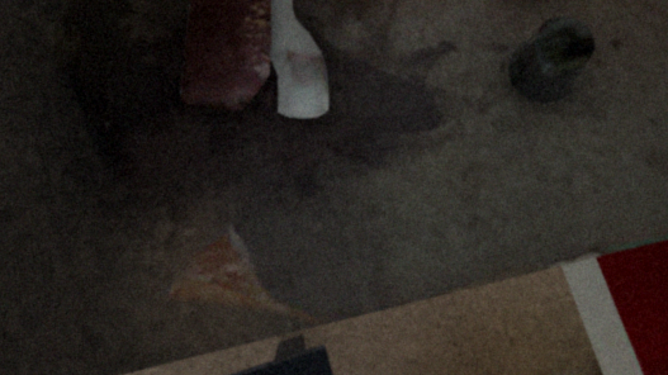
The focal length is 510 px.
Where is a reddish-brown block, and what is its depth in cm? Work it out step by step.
Location: (238, 9)
Opposite edges: (186, 33), (271, 38)
Size in pixels = √((271 - 186)² + (38 - 33)²) = 85 px
Actual size ≈ 6.1 cm
Depth = focal length × actual size / size in pixels = 510 × 6.1 / 85 = 36.6 cm
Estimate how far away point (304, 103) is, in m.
0.336
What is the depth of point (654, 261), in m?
0.685
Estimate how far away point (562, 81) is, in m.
0.301
